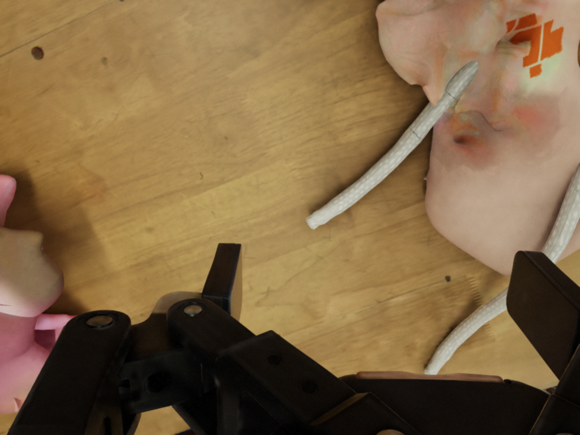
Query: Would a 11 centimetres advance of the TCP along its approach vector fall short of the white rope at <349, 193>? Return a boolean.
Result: true
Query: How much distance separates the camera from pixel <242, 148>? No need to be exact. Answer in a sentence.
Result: The estimated depth of pixel <242, 148> from the camera is 40 centimetres.
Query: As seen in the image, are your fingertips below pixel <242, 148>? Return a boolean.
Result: True.
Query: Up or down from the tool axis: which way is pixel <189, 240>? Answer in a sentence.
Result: In the gripper's frame, the vertical direction toward pixel <189, 240> is down.
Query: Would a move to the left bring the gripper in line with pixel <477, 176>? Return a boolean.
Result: false
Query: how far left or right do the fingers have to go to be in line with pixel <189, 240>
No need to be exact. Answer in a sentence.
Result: The sideways correction needed to align the end effector with pixel <189, 240> is 11 centimetres left.
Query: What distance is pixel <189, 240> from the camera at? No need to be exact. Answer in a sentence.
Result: Measured from the camera, pixel <189, 240> is 43 centimetres away.
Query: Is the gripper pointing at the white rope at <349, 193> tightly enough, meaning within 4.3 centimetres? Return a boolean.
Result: false
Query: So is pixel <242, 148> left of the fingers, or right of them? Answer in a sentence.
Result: Measured against the claw, pixel <242, 148> lies left.
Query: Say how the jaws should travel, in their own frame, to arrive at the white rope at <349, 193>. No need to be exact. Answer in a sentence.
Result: In the end effector's own frame, reaching the white rope at <349, 193> takes a move of 2 centimetres right, 5 centimetres down and 21 centimetres forward.
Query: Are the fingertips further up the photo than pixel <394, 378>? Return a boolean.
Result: True.
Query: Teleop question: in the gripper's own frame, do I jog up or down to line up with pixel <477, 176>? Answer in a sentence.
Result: In the gripper frame, the vertical direction toward pixel <477, 176> is down.
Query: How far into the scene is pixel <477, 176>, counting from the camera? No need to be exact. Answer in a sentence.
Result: The distance between the lens and pixel <477, 176> is 36 centimetres.
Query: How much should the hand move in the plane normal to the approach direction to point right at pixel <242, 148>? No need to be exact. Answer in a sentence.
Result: The in-plane displacement from the gripper axis to pixel <242, 148> amounts to 6 centimetres left and 2 centimetres down.
